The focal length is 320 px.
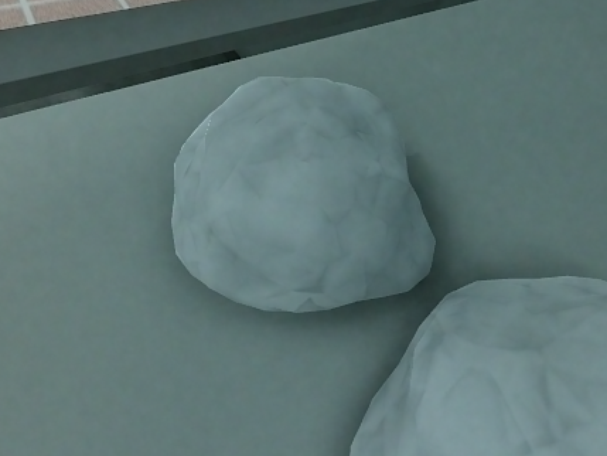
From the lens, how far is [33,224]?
0.397 ft

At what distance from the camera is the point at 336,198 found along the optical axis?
2.92 inches

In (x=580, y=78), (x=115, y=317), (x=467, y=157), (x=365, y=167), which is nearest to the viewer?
(x=365, y=167)

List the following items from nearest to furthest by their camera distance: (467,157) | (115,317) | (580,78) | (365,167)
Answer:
(365,167)
(115,317)
(467,157)
(580,78)

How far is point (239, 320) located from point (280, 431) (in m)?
0.03

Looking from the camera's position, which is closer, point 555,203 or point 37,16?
point 555,203

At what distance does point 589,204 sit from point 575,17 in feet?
0.64

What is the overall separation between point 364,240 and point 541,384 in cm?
4.4

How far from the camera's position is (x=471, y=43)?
17.8cm

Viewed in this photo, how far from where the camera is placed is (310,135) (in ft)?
0.26

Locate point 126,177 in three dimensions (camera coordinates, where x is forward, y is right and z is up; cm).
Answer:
(12.9, -6.1, 2.1)

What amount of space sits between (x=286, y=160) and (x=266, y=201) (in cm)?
1.1

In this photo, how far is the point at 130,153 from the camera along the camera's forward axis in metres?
0.14

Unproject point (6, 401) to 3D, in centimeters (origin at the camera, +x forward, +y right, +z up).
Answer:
(9.8, -7.0, -4.2)

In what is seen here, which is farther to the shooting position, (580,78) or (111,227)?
(580,78)

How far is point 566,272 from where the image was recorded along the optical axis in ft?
0.35

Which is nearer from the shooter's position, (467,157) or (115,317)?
(115,317)

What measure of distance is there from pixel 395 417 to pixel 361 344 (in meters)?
0.03

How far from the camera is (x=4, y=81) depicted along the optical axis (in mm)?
182

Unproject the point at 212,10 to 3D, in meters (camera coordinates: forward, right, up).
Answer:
(0.193, -0.048, 0.135)

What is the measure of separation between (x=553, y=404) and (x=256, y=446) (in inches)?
2.82

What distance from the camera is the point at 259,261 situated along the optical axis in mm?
77

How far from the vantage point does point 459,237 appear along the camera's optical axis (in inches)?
4.56
